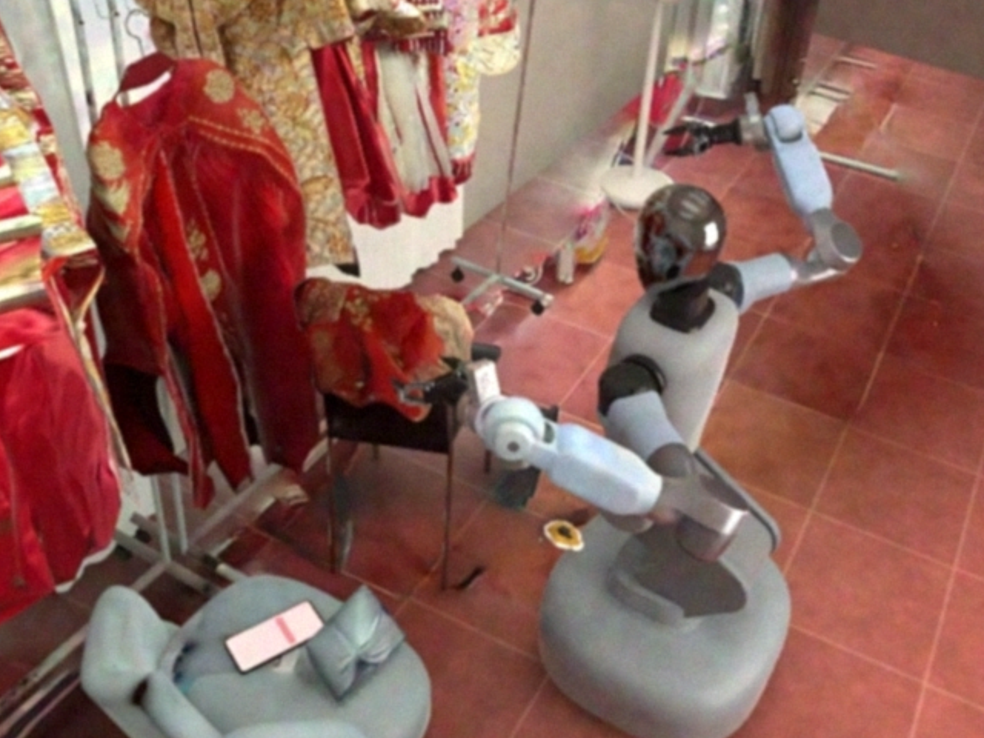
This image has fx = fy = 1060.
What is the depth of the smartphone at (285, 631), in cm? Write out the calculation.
Physical size ≈ 17.8 cm
Opposite edges: (231, 659), (319, 615)
Apparent size = √((319 − 231)² + (659 − 615)²) = 98 px
Depth = focal length × physical size ÷ apparent size = 1060 × 17.8 ÷ 98 = 192.5 cm
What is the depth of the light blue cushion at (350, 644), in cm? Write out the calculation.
Physical size ≈ 17.1 cm
Opposite edges: (320, 676), (387, 608)
Apparent size = √((387 − 320)² + (676 − 608)²) = 95 px
Depth = focal length × physical size ÷ apparent size = 1060 × 17.1 ÷ 95 = 190.8 cm
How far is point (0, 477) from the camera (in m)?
1.593
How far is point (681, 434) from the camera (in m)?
2.159
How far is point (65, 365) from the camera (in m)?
1.692
